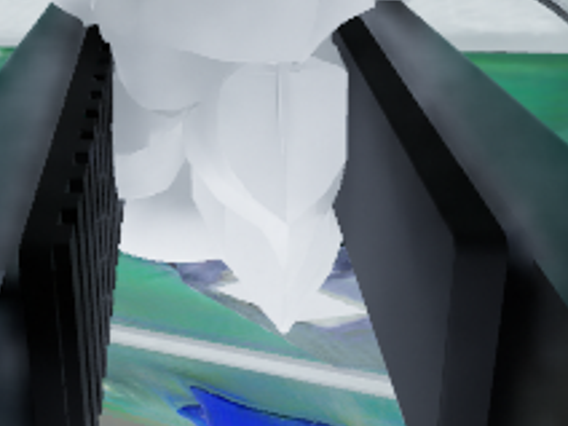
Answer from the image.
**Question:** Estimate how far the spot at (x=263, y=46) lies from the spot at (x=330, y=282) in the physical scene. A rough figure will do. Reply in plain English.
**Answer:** The Euclidean distance from the spot at (x=330, y=282) to the spot at (x=263, y=46) measures 0.41 metres.

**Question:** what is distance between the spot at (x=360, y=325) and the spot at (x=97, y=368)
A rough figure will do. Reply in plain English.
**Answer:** Going straight from the spot at (x=360, y=325) to the spot at (x=97, y=368) covers 0.48 metres.

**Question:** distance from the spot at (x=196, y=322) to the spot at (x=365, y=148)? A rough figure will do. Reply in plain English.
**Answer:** The estimated distance from the spot at (x=365, y=148) to the spot at (x=196, y=322) is 0.64 metres.

